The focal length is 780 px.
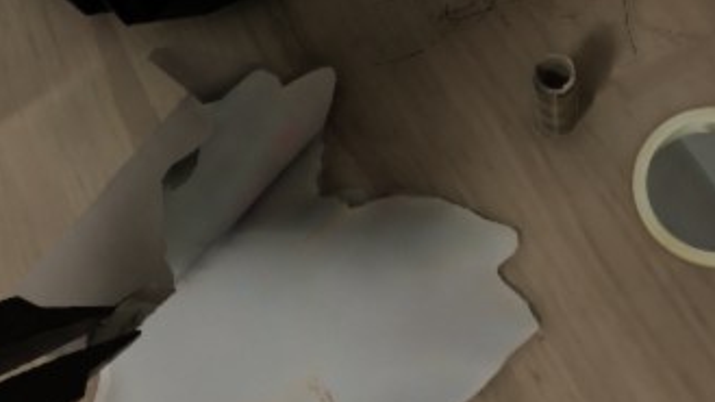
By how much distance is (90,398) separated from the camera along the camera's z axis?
0.388 meters

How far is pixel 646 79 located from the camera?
349mm

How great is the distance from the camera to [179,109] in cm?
31.3

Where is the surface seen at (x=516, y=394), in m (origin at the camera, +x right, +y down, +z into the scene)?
(0.069, 0.083, 0.337)

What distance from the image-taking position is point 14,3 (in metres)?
0.451

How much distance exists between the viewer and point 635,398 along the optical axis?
0.323 m

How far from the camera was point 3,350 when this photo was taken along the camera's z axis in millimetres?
214

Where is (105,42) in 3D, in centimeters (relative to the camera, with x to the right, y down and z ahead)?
(-13.2, -8.6, 43.0)

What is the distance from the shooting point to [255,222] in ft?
1.240

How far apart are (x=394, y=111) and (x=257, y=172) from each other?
71mm

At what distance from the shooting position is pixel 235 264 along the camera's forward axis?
375 mm

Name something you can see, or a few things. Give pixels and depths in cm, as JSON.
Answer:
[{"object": "khaki thread spool", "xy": [559, 94], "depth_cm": 30.0}]

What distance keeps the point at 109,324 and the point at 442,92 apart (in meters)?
0.192
